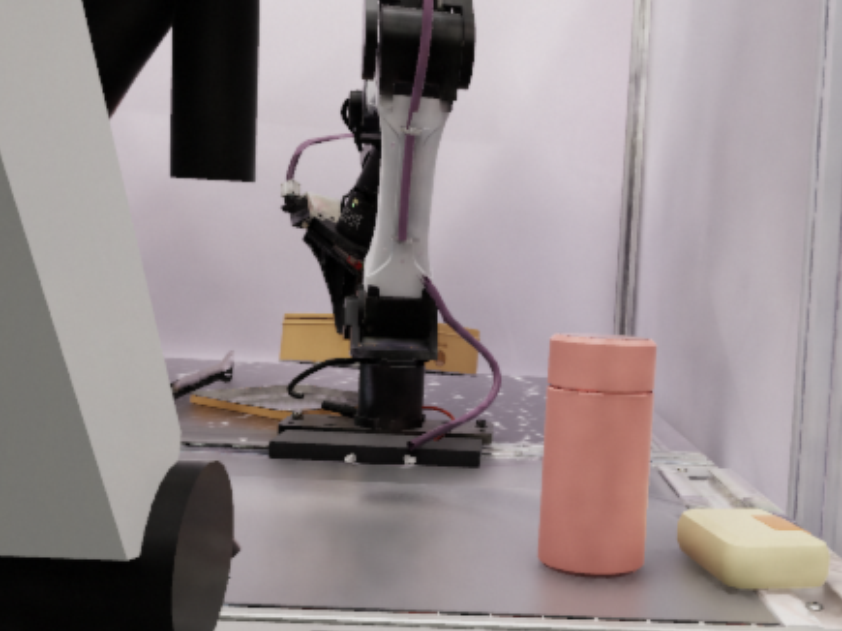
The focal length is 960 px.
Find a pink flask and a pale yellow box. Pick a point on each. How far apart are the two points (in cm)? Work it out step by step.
Pink flask: at (610, 484), depth ≈ 52.9 cm
Pale yellow box: at (746, 540), depth ≈ 52.4 cm
Gap in the image plane ≈ 7.9 cm
Depth gap = 52.9 − 52.4 = 0.5 cm
Distance = √(gap in the image plane² + depth gap²) = √(7.9² + 0.5²) = 7.9 cm
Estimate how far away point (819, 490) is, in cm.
68.4
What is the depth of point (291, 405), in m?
1.170
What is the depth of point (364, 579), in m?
0.507
